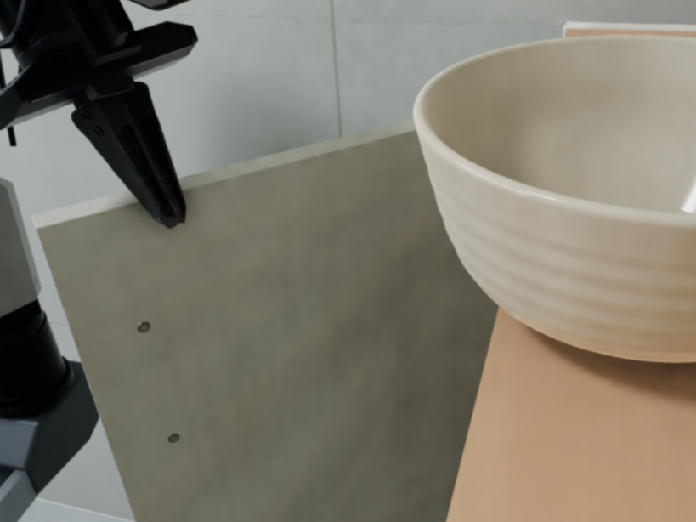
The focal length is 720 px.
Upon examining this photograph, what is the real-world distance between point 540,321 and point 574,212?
4.8 centimetres

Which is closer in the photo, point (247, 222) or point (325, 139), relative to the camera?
point (247, 222)

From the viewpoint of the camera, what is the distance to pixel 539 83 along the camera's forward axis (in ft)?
0.909

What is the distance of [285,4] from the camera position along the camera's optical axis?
2.046 ft

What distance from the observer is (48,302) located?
3.040ft

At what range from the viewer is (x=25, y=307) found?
2.233ft

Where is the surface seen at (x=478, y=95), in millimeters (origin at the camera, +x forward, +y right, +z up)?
(264, 48, 61)

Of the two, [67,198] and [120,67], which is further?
[67,198]

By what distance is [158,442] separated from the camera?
1.579 ft

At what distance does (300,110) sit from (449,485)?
14.80 inches

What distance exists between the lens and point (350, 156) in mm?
448

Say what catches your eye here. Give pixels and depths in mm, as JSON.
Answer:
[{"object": "cream ribbed deep bowl", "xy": [640, 241], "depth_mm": 163}]

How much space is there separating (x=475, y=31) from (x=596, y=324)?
0.447 m

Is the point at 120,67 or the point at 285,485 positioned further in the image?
the point at 285,485

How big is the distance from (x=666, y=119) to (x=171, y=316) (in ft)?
0.974

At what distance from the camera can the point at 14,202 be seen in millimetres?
623

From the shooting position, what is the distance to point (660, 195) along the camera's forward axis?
0.902 ft

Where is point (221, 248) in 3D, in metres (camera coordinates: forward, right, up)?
(0.435, -0.076, 0.007)
